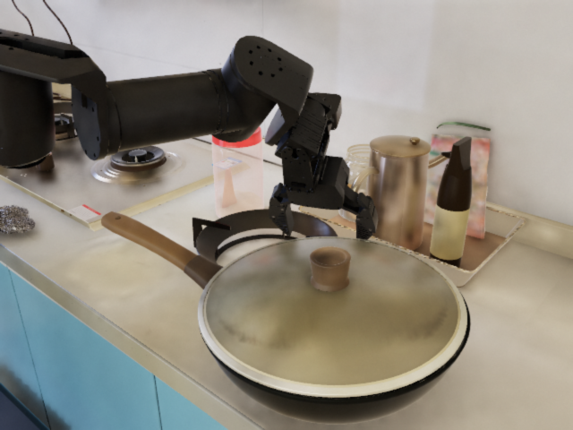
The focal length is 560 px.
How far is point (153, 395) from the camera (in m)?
0.904
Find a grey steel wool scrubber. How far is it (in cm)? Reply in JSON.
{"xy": [21, 223], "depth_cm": 105.6}
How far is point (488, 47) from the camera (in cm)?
97.7
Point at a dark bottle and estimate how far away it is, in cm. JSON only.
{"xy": [446, 245], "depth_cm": 92.1}
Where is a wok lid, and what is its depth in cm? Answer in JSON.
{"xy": [346, 348], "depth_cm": 58.7}
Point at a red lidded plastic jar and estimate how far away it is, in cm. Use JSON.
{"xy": [246, 170], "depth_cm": 106.4}
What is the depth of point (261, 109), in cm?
65.5
